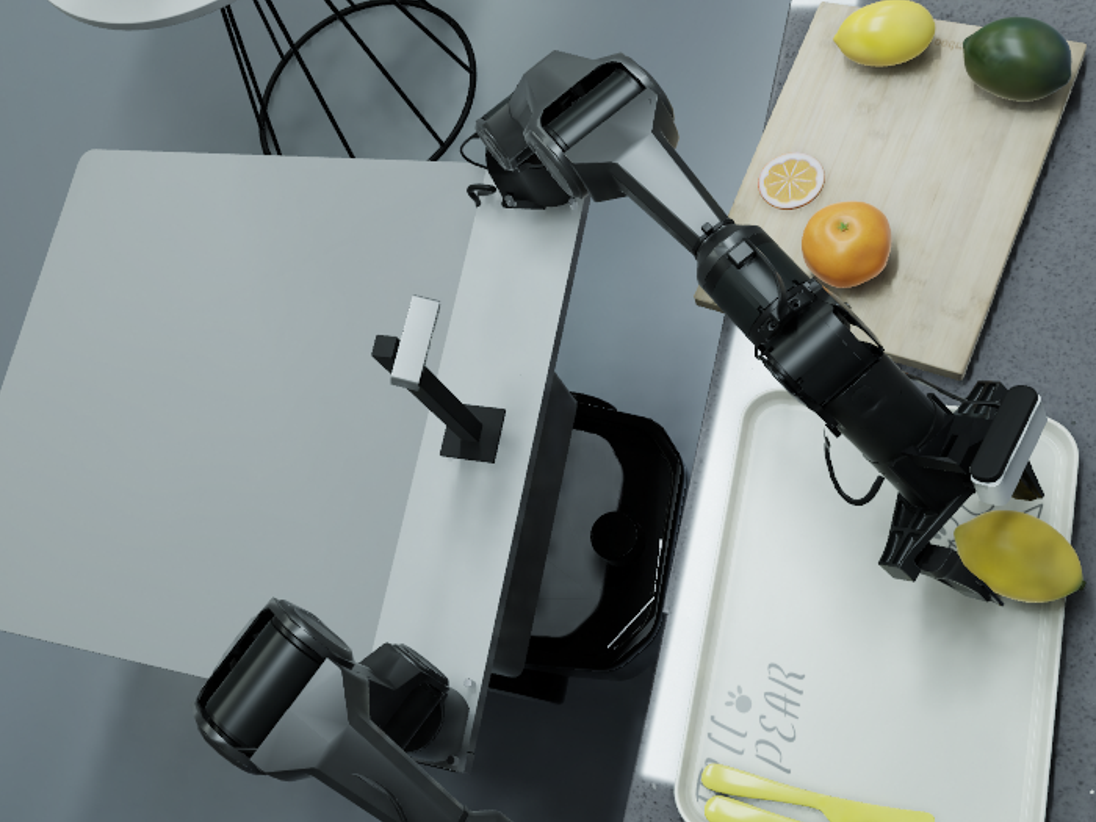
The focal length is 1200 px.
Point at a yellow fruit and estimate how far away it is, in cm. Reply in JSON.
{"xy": [901, 32], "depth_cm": 103.8}
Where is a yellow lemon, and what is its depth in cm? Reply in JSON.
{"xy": [1015, 558], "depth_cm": 86.6}
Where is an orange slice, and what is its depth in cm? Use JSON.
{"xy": [783, 180], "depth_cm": 107.7}
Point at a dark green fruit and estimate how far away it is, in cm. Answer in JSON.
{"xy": [1013, 61], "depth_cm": 98.7}
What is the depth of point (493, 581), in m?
1.172
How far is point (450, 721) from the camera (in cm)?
108.4
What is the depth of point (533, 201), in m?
1.293
